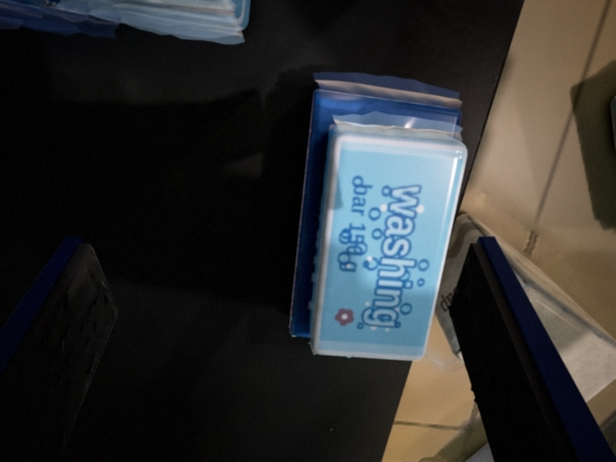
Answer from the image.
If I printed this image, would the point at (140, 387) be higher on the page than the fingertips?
No.
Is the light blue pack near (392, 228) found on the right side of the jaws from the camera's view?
Yes.
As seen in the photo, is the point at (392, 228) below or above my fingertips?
Above.
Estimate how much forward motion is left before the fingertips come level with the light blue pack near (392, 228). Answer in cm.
5.5 cm.
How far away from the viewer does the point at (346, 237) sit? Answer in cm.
17.4 cm.
